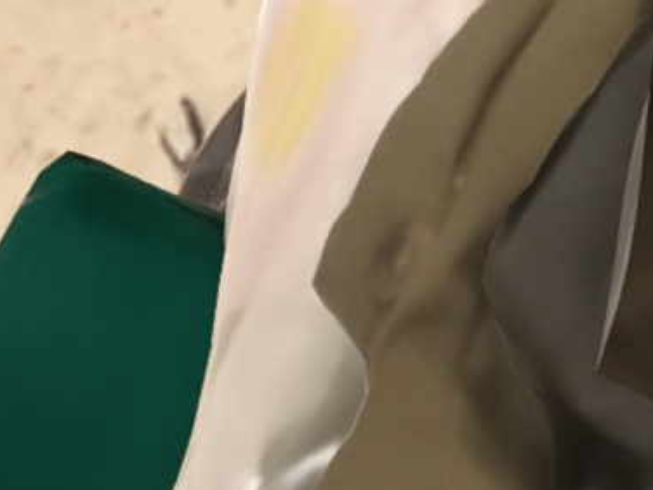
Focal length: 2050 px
[INFO] camera depth of the surface at (488,136) (inches): 16.9
[INFO] the surface at (457,310) observed depth (inches): 16.0
[INFO] depth at the surface at (303,178) (inches): 18.6
[INFO] d(the surface at (457,310), the surface at (587,235)) (inches): 1.3
[INFO] the surface at (315,242) camera distance (inches): 18.1
[INFO] the surface at (572,129) depth value (inches): 15.8
[INFO] estimated depth of the surface at (457,91) (inches): 17.3
